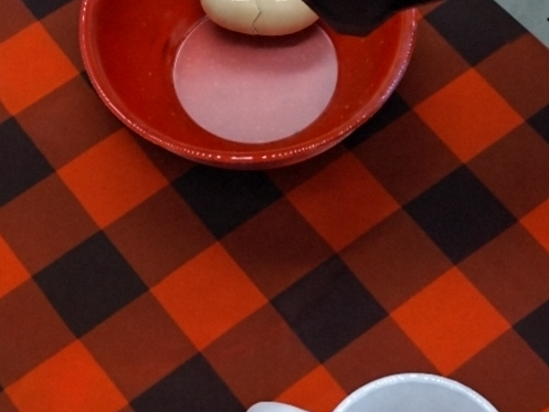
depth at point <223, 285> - 70 centimeters.
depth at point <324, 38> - 76 centimeters.
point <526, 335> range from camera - 68 centimeters.
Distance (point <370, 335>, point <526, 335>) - 7 centimeters.
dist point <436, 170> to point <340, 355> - 11 centimeters.
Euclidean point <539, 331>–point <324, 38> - 19 centimeters.
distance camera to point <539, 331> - 68 centimeters.
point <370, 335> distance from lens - 68 centimeters.
